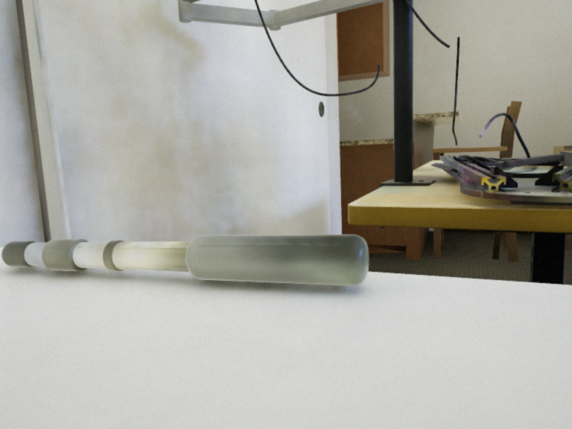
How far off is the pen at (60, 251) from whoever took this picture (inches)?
6.2

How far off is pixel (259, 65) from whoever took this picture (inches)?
46.5

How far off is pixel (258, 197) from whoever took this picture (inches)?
46.7

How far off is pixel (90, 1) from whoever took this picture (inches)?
26.0

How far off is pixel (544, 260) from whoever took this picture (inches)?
51.1

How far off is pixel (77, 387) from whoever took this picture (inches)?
3.2

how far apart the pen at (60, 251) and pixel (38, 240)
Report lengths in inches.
22.1

